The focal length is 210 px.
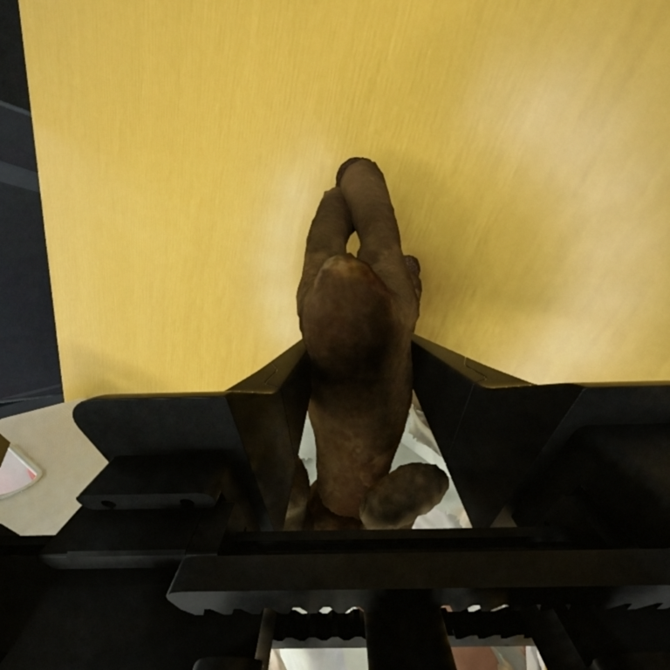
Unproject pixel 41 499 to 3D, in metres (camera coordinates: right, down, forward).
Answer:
(-0.294, 0.165, 0.213)

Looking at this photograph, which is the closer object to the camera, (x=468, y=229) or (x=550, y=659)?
(x=550, y=659)

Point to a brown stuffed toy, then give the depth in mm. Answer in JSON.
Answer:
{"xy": [360, 298], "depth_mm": 58}

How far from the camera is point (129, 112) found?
227mm

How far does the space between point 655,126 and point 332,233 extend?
172 mm

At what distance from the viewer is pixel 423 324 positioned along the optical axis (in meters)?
0.161

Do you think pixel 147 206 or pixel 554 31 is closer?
pixel 554 31

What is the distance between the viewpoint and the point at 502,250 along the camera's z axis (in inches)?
5.38

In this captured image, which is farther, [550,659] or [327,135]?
[327,135]

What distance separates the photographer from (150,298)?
0.881ft

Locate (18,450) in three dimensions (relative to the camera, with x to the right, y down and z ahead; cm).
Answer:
(-38.2, 14.0, 25.6)

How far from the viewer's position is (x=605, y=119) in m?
0.112

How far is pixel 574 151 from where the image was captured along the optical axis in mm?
118

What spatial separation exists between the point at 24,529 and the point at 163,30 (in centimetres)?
46.8

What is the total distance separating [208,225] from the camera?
21.6 centimetres

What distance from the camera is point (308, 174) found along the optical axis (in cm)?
17.2

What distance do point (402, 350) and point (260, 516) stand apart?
65 millimetres

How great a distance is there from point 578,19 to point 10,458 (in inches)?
29.27
